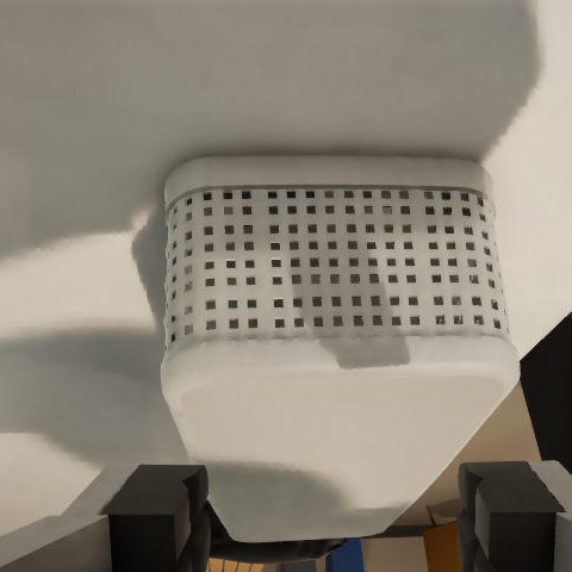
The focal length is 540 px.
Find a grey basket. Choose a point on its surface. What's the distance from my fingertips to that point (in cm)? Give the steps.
Where the fingertips would meet: at (333, 501), depth ≈ 8.7 cm
Grey basket: at (362, 396), depth ≈ 13.1 cm
Forward = object depth - fingertip depth = 13.1 - 8.7 = 4.4 cm
Right of the fingertips ≈ 0.7 cm
Down from the fingertips ≈ -0.8 cm
Total distance = √(forward² + right² + down²) = √(4.4² + 0.7² + (-0.8)²) = 4.5 cm
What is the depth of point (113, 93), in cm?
12.8
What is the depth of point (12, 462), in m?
0.36
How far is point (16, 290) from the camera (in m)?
0.19
